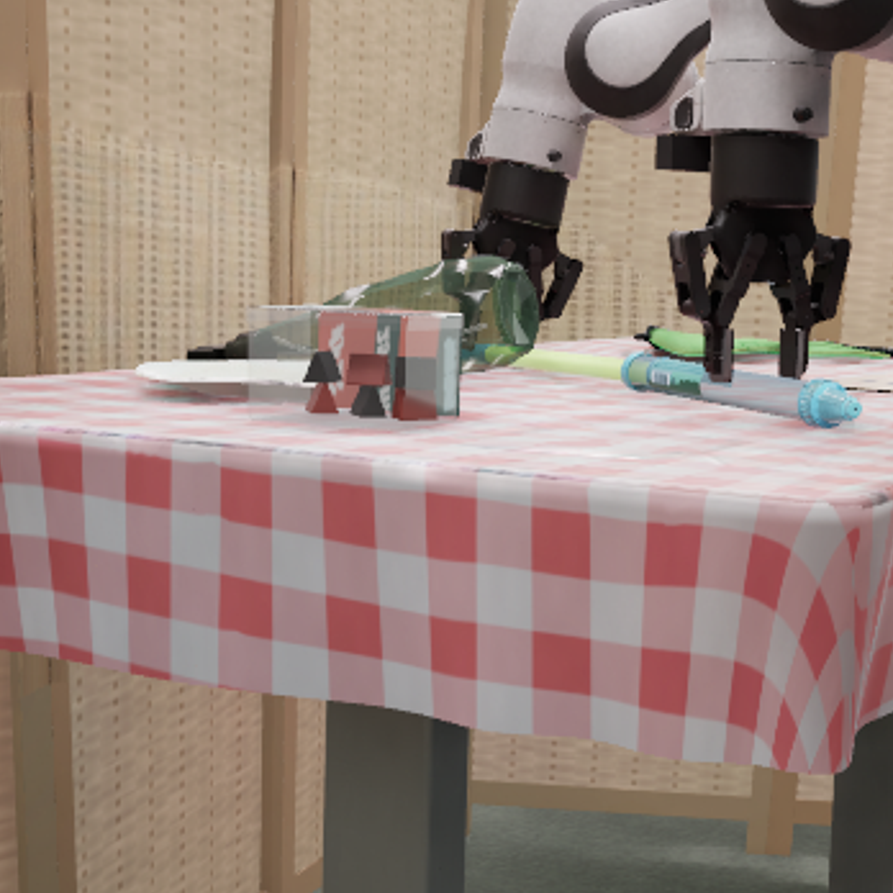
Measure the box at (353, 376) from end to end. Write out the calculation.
Actual size ≈ 12.5 cm
Edge pixels: (249, 374), (459, 380)
Apparent size = √((459 − 249)² + (380 − 374)²) = 210 px
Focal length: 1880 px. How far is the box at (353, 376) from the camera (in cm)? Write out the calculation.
Depth = focal length × actual size / apparent size = 1880 × 12.5 / 210 = 111.9 cm
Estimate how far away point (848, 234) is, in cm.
255.6
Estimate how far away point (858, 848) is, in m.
2.139
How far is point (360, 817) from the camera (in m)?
1.195
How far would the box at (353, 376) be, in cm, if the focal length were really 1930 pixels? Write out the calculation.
Depth = focal length × actual size / apparent size = 1930 × 12.5 / 210 = 114.9 cm
